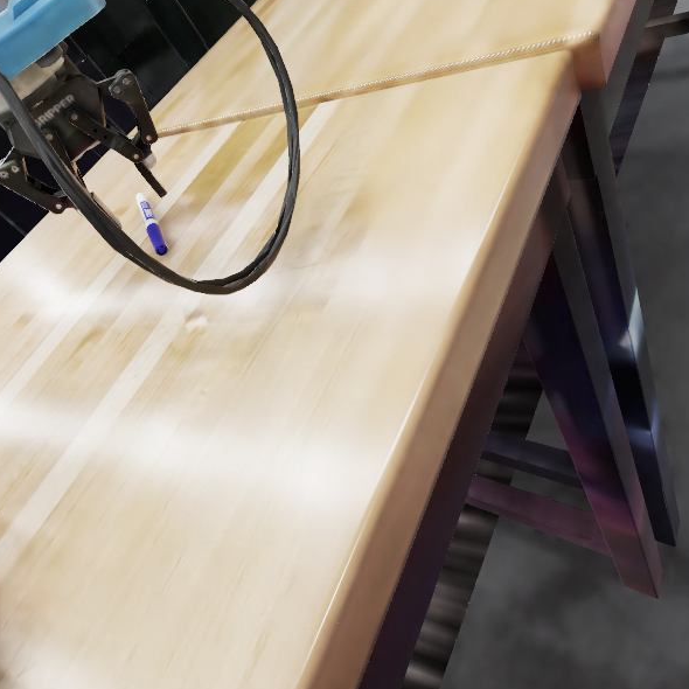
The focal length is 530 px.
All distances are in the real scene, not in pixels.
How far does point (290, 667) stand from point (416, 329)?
141 millimetres

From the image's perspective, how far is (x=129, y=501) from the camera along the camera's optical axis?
27.2 cm

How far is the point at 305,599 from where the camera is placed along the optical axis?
20.7 centimetres

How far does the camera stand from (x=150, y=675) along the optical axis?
21.5cm

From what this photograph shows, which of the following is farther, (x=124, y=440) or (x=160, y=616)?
(x=124, y=440)

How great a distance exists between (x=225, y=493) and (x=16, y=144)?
0.320 meters

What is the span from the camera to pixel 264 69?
0.584 metres

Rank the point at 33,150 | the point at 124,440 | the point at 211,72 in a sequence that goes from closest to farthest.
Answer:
the point at 124,440 → the point at 33,150 → the point at 211,72

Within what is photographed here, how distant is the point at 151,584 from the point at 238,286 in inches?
5.57

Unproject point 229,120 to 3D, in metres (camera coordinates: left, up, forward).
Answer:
(0.129, 0.251, 0.549)

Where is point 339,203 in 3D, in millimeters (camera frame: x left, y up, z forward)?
(5, 96, 347)

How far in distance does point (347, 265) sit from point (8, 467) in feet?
0.838

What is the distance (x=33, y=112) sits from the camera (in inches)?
14.04

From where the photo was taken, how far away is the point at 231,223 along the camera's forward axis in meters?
0.396

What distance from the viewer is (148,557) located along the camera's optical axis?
247mm

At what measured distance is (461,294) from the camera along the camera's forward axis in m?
0.259

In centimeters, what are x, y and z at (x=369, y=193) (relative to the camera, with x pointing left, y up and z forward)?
(-1.5, 10.0, 33.9)

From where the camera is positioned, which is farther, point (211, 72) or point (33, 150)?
point (211, 72)

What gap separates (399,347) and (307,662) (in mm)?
127

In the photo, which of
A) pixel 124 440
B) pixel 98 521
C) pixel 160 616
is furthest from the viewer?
pixel 124 440

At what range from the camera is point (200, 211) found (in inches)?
17.03

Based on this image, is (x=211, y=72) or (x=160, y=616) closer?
(x=160, y=616)

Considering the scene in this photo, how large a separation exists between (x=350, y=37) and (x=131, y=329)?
382 mm
